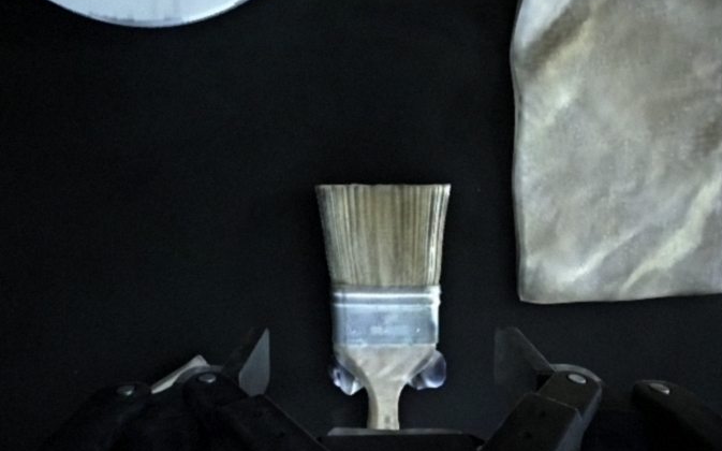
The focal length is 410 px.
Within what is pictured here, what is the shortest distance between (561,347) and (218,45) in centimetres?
24.4

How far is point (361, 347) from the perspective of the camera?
0.218m

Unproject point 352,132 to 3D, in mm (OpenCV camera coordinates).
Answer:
(-4, -48, 215)

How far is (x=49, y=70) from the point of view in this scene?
8.29 inches

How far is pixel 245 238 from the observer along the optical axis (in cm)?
22.3

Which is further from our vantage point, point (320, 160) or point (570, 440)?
point (320, 160)

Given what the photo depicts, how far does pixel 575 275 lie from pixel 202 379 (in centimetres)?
19.1

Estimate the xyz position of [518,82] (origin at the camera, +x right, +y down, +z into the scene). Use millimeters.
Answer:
(77, -70, 204)

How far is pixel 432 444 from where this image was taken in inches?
3.48

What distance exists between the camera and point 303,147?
216 millimetres

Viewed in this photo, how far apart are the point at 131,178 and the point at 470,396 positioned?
0.220m

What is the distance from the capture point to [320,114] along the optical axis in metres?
0.214

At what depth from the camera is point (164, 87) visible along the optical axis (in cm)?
21.2

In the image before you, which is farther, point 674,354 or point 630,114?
point 674,354

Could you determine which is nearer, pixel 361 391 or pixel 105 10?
pixel 105 10

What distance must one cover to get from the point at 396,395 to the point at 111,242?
6.85 inches

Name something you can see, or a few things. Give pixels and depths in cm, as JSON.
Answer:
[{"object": "paint brush", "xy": [402, 231], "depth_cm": 20.7}, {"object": "beige cloth", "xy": [635, 206], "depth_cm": 21.4}]

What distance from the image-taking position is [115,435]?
91 millimetres
